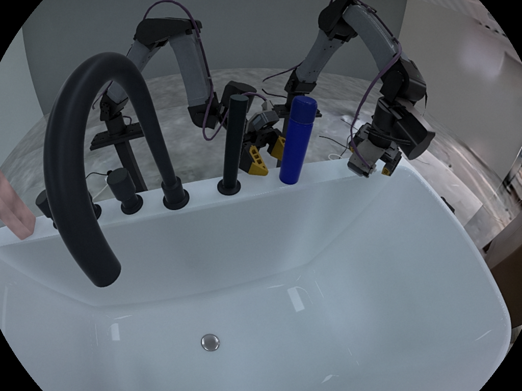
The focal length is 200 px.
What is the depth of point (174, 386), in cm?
41.9
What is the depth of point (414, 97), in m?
0.256
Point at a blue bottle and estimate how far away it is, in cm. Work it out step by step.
Position in the image: (293, 156)
Opposite edges: (283, 149), (305, 154)
Span in the image = sqrt((305 - 283)**2 + (154 - 149)**2) = 23 px
Real span ~ 4.2 cm
Depth = focal length * real span / span in the image = 200 * 4.2 / 23 = 36.5 cm
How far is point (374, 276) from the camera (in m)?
0.561
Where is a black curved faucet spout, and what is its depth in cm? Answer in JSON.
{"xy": [62, 145], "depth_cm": 5.8}
